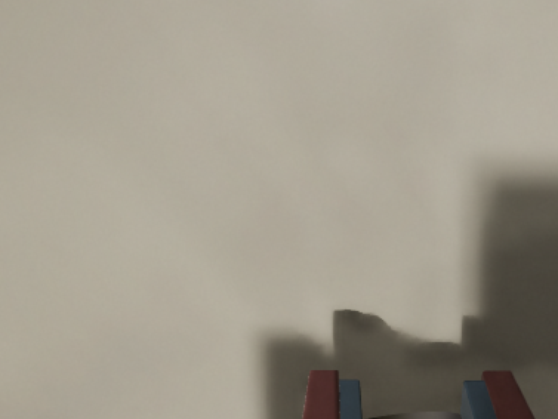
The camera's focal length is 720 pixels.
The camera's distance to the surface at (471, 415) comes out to 9.9 centimeters.
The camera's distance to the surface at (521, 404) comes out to 9.8 centimeters.
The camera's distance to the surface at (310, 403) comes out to 10.0 centimeters.
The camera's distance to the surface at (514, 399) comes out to 9.9 centimeters.
